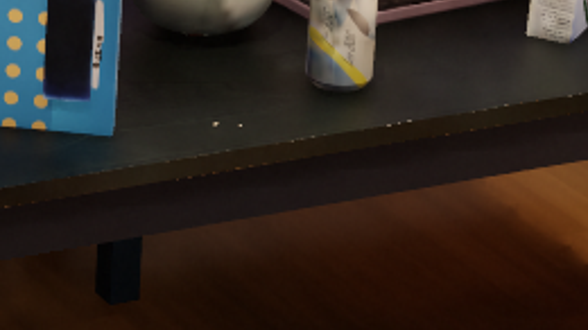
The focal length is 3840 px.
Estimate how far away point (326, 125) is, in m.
3.70
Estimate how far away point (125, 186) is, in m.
3.60
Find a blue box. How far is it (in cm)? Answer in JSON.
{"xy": [12, 68], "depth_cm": 365.2}
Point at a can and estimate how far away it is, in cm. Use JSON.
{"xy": [338, 44], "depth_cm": 375.3}
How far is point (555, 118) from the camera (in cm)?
388.8
